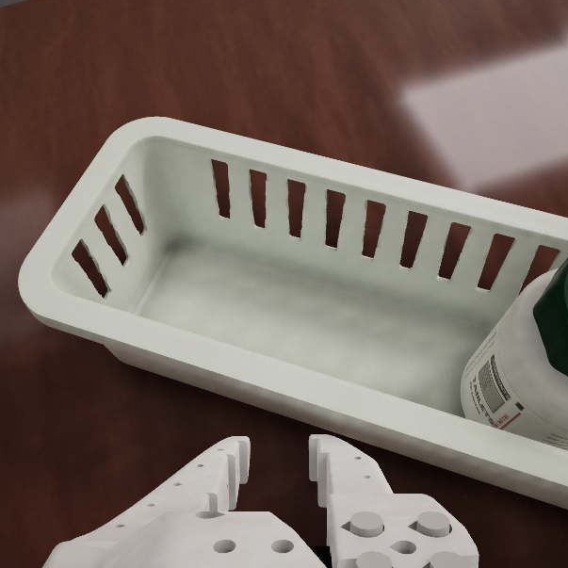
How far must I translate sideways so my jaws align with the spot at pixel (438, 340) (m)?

0.047 m to the right.

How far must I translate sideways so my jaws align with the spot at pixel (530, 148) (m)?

0.100 m to the right.

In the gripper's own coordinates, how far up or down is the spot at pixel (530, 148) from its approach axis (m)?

0.077 m up.

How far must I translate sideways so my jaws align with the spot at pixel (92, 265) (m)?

0.085 m to the left.

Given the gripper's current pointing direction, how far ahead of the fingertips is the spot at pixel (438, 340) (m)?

0.063 m.

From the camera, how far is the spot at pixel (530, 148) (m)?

0.292 m.

